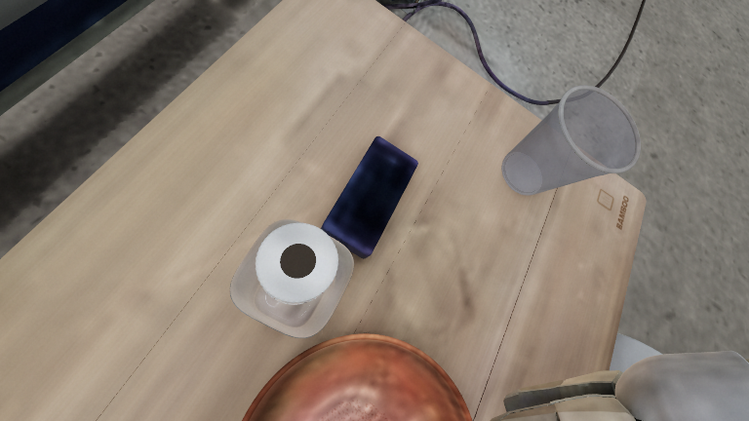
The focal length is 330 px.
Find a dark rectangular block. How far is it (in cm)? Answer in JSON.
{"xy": [370, 189], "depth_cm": 37.1}
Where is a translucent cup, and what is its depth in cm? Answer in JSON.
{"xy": [608, 128], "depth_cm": 39.2}
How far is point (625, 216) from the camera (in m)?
0.497
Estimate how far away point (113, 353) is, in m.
0.290
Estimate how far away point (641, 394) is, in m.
0.214
